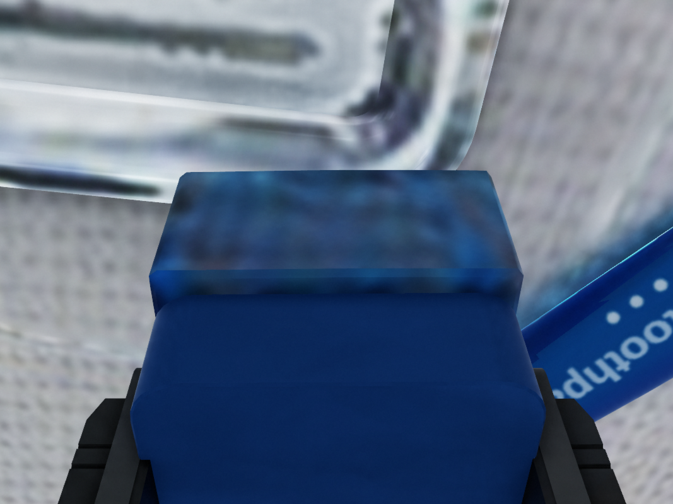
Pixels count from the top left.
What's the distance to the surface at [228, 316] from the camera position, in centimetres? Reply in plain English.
The range from the camera to the surface at [228, 316] is 11.9 cm.
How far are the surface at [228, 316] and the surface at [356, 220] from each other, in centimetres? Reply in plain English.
The distance separating the surface at [228, 316] and the surface at [356, 220] is roughly 2.9 cm.
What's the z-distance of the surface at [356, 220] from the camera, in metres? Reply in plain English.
The distance from the camera to the surface at [356, 220] is 0.133 m.
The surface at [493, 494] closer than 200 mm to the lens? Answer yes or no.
yes
